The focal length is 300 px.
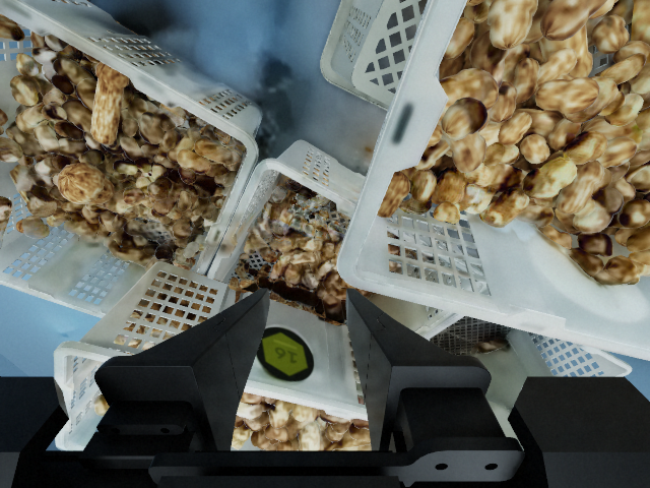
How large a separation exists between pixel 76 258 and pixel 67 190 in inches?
9.27

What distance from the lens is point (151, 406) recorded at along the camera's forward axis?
0.288 feet

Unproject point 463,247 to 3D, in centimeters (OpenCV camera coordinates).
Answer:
(12.0, 0.3, 25.8)

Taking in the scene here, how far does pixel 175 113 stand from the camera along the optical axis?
16.46 inches

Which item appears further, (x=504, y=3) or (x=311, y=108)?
(x=311, y=108)

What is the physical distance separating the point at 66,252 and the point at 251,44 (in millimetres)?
529

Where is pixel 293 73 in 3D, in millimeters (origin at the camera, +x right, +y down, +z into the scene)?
(-46, -243, 425)

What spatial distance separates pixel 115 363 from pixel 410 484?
8.5 centimetres

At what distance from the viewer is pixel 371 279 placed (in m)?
0.209

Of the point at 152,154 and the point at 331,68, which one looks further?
the point at 152,154

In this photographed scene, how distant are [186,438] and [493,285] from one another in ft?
0.755

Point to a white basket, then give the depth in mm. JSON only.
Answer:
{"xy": [337, 60], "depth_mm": 358}

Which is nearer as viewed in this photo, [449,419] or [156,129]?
[449,419]

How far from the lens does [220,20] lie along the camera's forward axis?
0.393 meters

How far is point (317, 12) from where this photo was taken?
1.245 feet

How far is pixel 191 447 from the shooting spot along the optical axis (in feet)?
0.277

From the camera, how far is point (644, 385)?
0.842 m

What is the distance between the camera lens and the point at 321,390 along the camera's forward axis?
0.396m
